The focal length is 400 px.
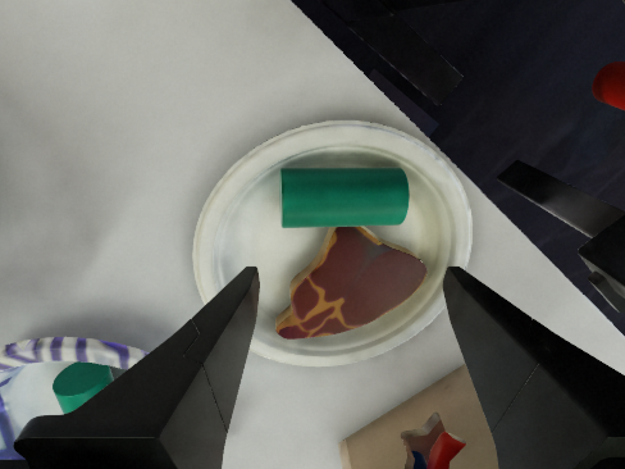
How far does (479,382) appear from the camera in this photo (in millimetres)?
119

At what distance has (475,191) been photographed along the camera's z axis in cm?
22.4

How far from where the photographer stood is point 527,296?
265mm

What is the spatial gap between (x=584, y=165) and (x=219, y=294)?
1.24 metres

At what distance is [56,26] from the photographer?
167mm

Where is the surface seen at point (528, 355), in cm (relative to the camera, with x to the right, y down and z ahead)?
(5.1, 2.9, 9.3)

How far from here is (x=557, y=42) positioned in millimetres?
919

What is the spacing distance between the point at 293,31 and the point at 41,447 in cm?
17.1

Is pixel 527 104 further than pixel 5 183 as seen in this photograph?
Yes

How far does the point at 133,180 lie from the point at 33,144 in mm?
44

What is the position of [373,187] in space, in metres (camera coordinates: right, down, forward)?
(0.028, -0.022, 0.185)

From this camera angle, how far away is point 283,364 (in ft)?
0.88

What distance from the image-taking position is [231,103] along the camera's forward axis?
18.8cm

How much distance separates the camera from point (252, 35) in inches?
6.96

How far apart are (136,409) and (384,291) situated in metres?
0.17

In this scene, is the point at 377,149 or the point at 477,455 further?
the point at 477,455

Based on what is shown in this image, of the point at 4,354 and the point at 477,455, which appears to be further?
the point at 477,455
